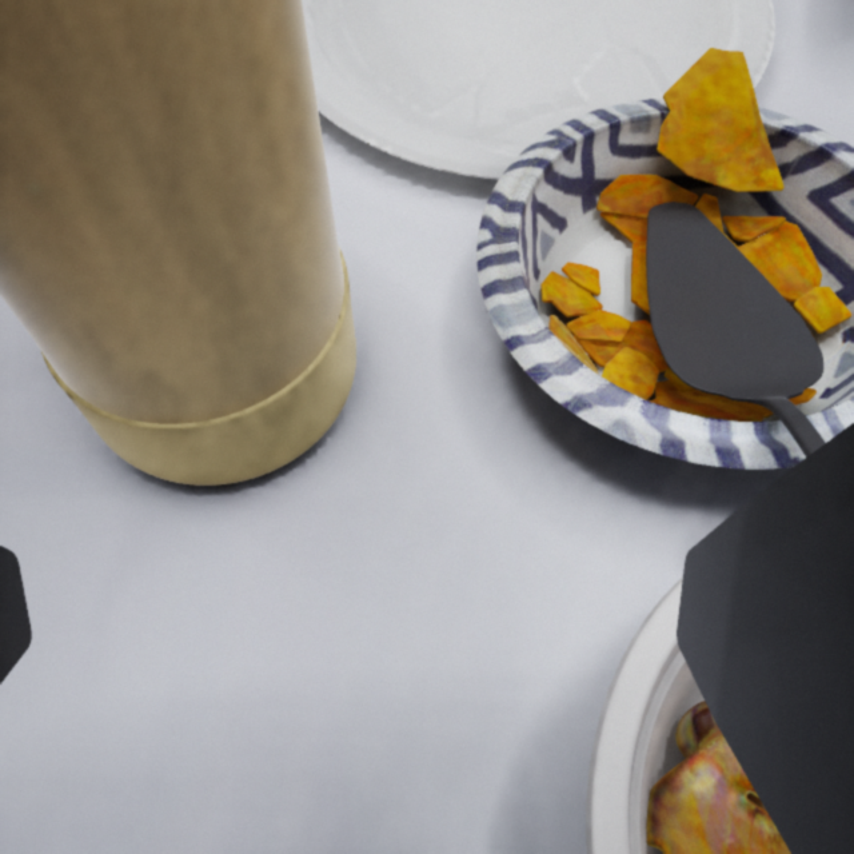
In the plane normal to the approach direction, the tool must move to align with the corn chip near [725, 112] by 114 mm right and 55 mm up.
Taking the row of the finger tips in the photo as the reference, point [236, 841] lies below it.
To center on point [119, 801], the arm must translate left.
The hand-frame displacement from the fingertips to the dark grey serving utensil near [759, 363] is 107 mm right, 16 mm down and 158 mm forward.
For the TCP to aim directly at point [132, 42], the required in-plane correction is 39 mm left and 62 mm up.
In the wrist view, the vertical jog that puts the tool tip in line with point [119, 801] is 121 mm down.
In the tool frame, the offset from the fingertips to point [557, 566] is 48 mm right, 77 mm down and 144 mm forward.
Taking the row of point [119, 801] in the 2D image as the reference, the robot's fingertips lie above it.
